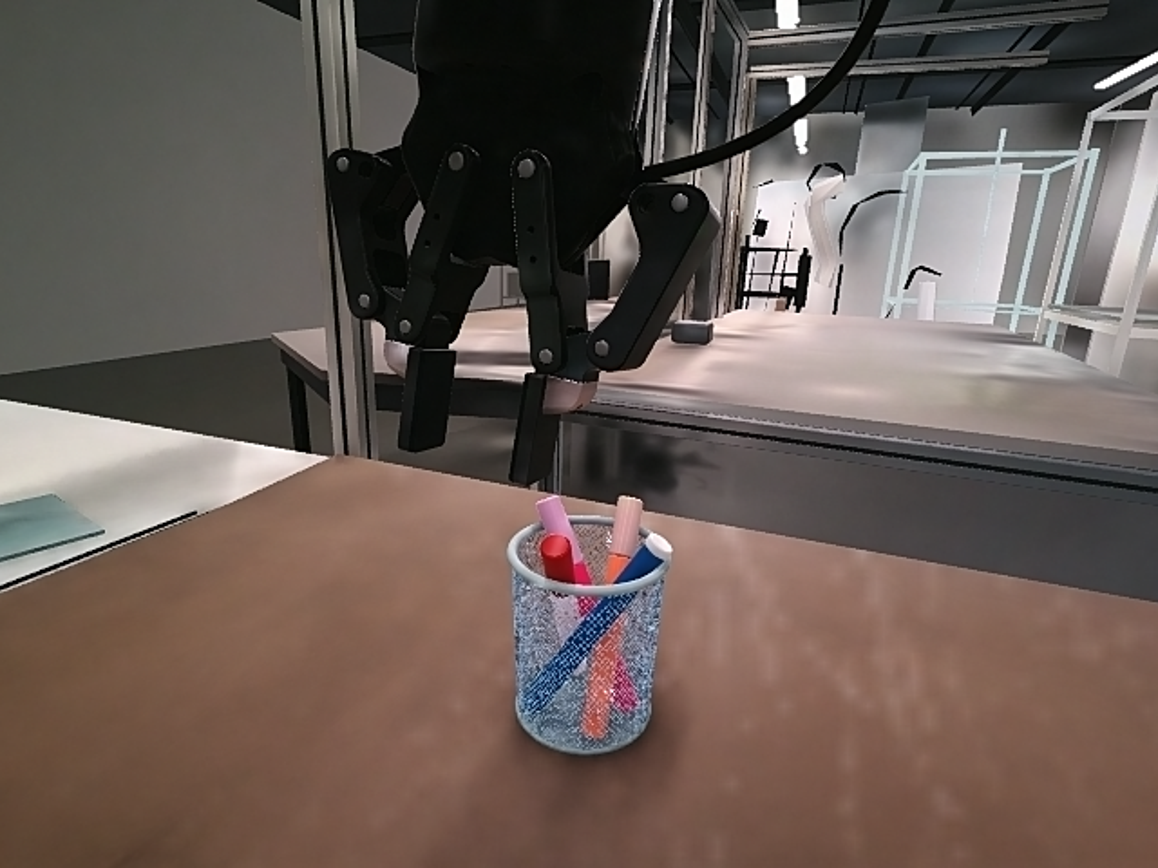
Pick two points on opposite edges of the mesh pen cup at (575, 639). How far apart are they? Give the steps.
Actual span: about 7.9 cm
Opposite edges: (514, 632), (656, 650)
Span in pixels = sqrt((656 - 514)^2 + (650 - 632)^2) = 143 px
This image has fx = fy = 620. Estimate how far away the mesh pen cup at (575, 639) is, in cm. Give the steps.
Distance from the camera = focal length * actual span / span in pixels = 620 * 7.9 / 143 = 34.3 cm
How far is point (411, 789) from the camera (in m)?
0.313
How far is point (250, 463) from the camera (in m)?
0.777
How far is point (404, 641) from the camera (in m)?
0.431
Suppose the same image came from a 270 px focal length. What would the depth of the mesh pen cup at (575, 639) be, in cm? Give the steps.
Distance from the camera = focal length * actual span / span in pixels = 270 * 7.9 / 143 = 14.9 cm
